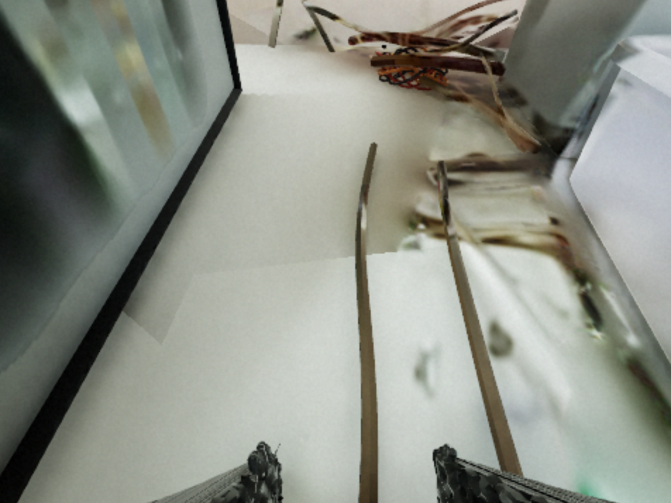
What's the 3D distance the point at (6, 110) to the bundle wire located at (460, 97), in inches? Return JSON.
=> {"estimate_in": 9.9}
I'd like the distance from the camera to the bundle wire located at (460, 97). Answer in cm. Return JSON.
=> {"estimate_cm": 23.7}
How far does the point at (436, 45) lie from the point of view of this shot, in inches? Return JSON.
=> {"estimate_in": 10.6}
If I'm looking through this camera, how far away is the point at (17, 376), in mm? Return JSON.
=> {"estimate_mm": 74}
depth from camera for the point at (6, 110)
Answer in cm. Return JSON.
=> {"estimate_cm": 7.1}
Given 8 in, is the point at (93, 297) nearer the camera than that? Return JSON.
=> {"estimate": true}
